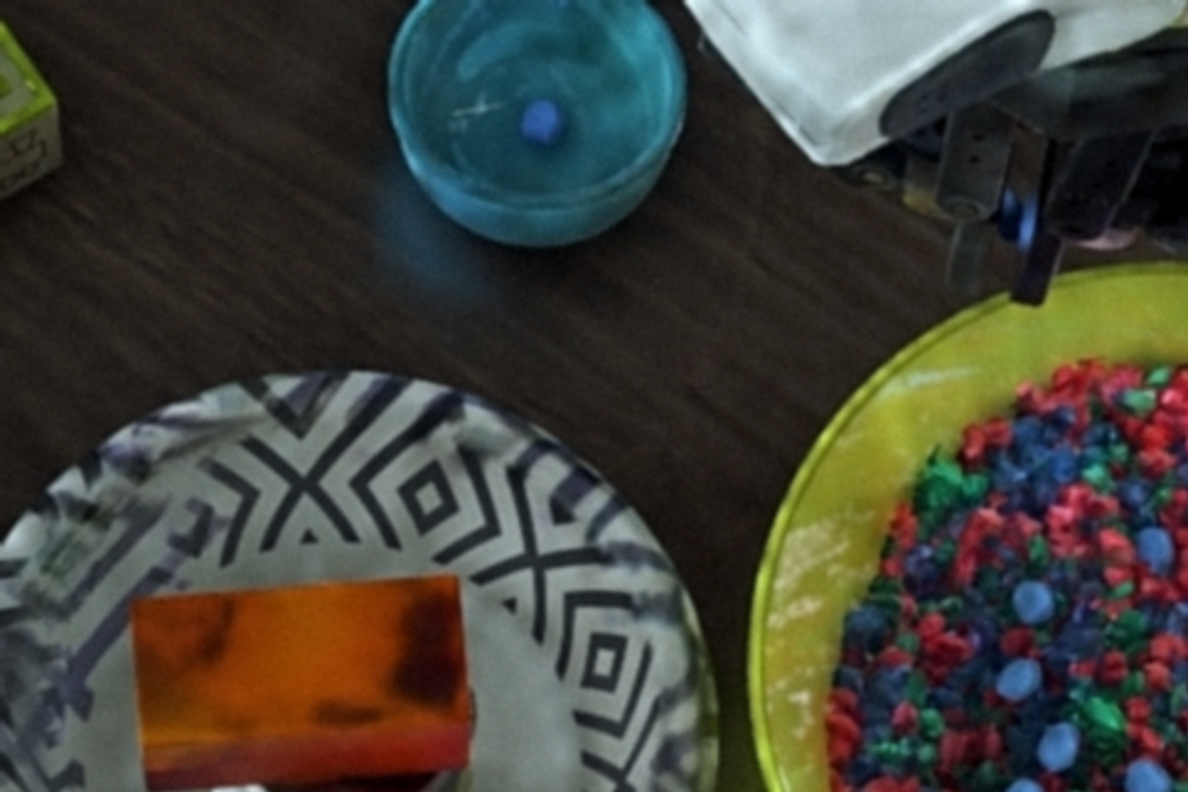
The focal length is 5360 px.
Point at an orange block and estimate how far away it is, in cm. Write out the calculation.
Location: (357, 682)
Opposite edges: (137, 696), (466, 670)
Span in pixels = √((466 - 137)² + (696 - 670)²) = 330 px
Physical span ≈ 5.9 cm
Distance from the camera = focal length · physical span / span in pixels = 5360 · 5.9 / 330 = 95.8 cm
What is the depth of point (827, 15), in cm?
83.0
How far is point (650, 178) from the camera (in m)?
1.121
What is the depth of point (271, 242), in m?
1.139
